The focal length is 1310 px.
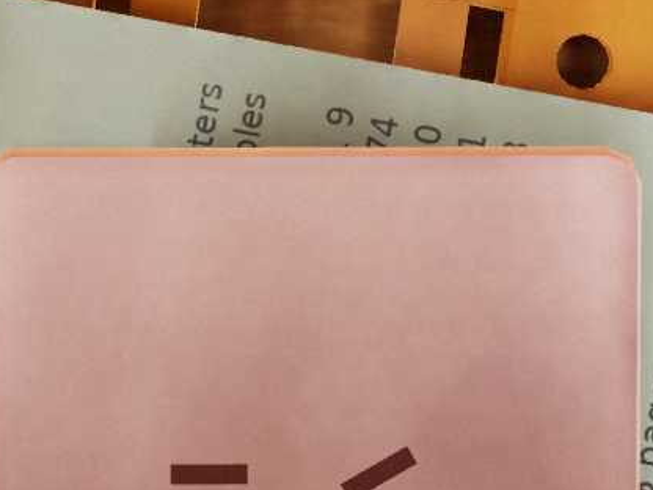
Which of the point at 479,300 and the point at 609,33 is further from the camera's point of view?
the point at 609,33

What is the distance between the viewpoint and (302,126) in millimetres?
187

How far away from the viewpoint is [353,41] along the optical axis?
234 mm

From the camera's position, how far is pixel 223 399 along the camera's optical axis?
0.115 metres

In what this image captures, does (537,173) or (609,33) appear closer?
(537,173)

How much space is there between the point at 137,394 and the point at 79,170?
2.0 cm

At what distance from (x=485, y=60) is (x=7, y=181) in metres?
0.136

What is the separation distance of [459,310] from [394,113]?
0.076 m

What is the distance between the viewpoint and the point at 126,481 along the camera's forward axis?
0.378 ft

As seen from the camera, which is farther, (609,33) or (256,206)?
(609,33)

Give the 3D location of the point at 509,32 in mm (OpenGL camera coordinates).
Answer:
(29, 34, -209)

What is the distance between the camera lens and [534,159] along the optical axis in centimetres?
11.6

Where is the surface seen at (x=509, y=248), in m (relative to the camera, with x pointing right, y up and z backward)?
(0.016, 0.000, -0.116)

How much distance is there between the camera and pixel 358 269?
115 millimetres

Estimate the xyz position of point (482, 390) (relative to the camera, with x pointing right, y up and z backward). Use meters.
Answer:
(0.014, -0.013, -0.116)

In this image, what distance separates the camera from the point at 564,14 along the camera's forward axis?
210 millimetres

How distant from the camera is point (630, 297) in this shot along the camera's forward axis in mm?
117

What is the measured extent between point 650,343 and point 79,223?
0.339 feet

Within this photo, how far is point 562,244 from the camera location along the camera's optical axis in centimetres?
11.6
